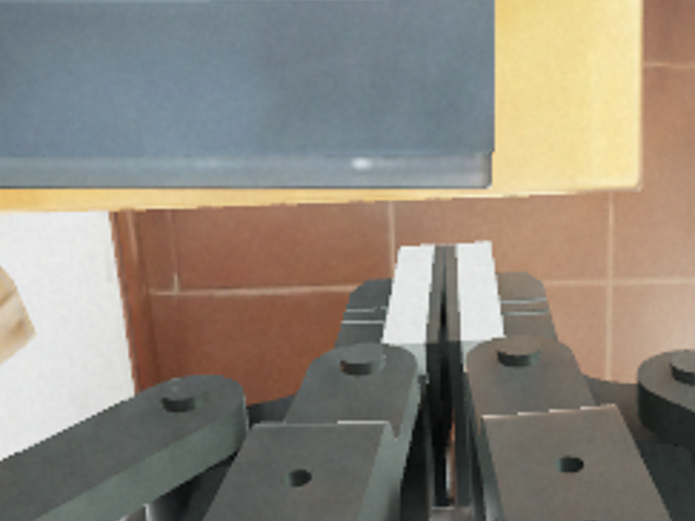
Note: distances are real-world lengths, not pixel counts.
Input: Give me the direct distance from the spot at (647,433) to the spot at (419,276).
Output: 4.5cm
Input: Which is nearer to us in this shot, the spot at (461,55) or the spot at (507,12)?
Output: The spot at (461,55)
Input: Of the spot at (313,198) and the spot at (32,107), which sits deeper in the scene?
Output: The spot at (313,198)
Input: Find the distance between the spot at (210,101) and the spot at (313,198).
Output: 20.7cm
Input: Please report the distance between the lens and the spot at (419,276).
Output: 14.2cm
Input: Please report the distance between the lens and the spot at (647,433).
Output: 10.6cm
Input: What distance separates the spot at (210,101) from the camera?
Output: 28.0cm
